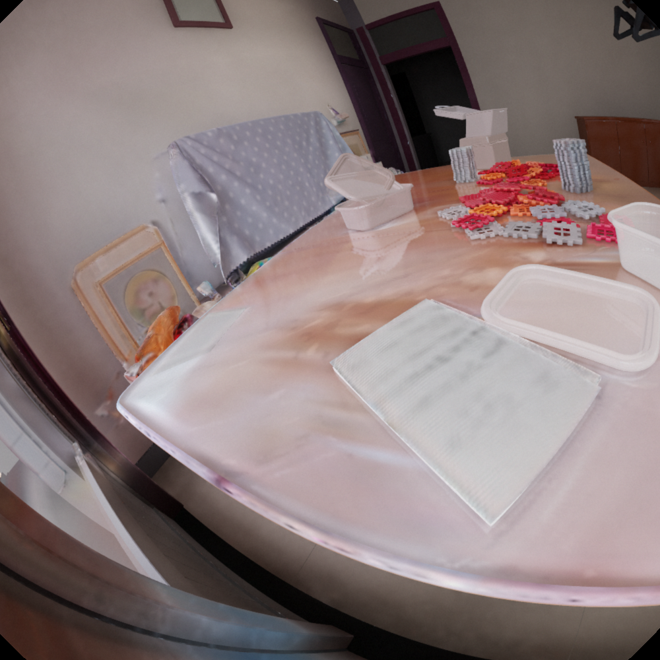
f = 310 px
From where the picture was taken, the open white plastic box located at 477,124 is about 0.671 m away.
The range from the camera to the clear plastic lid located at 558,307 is 0.218 m.
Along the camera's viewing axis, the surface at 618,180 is 0.405 m out.
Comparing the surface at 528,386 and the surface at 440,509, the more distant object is the surface at 528,386.
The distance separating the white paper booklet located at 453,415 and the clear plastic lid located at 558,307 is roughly 0.151 m.
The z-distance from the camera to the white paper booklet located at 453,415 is 0.170 m.
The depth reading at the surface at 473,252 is 0.350 m.
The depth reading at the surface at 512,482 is 0.122 m.
